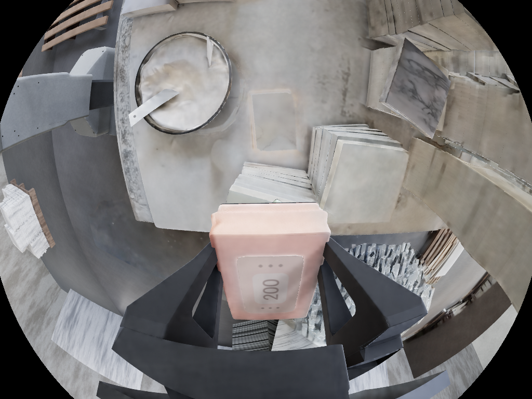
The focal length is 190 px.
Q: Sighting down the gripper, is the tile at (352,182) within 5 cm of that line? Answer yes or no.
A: No.
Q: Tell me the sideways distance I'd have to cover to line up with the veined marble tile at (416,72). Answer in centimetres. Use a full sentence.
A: The lateral move that lines the hand up with the veined marble tile at (416,72) is 18.4 cm right.
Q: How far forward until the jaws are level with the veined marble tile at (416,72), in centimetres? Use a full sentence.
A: Measured along the approach axis, the fingertips are short of the veined marble tile at (416,72) by 12.1 cm.
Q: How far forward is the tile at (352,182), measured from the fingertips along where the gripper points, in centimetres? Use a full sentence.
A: In the pointing direction, the distance still to close between the jaws and the tile at (352,182) is 9.9 cm.
